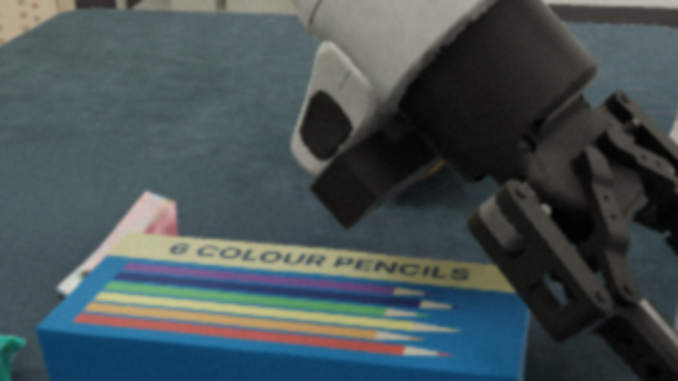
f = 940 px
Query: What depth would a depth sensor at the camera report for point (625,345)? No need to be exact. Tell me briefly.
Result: The depth of point (625,345) is 35 cm.
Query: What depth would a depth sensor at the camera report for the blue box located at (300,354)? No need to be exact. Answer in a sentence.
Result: The depth of the blue box located at (300,354) is 39 cm.
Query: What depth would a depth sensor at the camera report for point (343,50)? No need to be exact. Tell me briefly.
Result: The depth of point (343,50) is 39 cm.
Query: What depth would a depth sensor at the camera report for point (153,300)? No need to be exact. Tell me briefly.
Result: The depth of point (153,300) is 44 cm.
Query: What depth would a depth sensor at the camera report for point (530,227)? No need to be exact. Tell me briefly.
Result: The depth of point (530,227) is 34 cm.
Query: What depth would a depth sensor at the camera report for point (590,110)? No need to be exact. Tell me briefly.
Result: The depth of point (590,110) is 41 cm.
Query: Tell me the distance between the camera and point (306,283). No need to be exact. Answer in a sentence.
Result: In this image, the depth of point (306,283) is roughly 45 cm.
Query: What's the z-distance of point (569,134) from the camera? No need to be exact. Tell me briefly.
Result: The picture puts point (569,134) at a depth of 39 cm.
